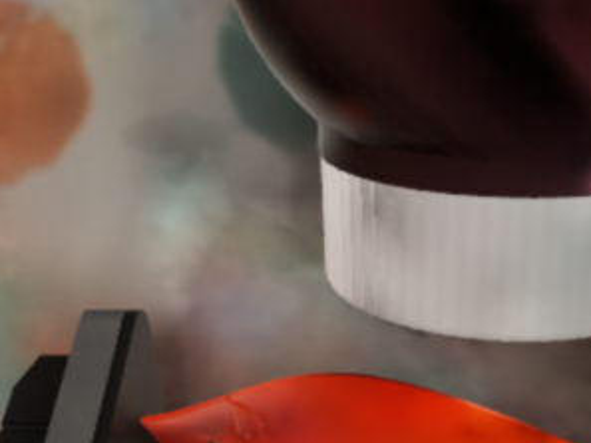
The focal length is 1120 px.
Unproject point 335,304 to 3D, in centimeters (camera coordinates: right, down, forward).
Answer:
(0.6, 1.2, 15.8)

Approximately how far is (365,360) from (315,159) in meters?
0.030

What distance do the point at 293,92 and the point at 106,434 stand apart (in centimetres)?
4.3

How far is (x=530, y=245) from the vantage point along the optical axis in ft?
0.332

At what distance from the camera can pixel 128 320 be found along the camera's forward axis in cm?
13.4

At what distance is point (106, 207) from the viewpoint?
0.515 ft

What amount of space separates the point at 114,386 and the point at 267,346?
0.038 m

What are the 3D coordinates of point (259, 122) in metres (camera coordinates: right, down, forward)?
(-0.005, -0.013, 0.152)

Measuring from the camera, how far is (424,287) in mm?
106

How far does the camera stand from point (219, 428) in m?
0.132

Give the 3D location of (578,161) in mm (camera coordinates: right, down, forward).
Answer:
(25, -5, 99)

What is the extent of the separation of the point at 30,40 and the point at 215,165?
0.029 metres

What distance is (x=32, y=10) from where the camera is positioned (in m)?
0.150

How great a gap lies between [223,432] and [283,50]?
53 mm

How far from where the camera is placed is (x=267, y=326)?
0.525 feet

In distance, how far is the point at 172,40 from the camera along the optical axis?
14.9 cm

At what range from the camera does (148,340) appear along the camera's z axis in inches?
5.52

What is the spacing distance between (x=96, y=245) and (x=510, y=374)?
0.061 metres
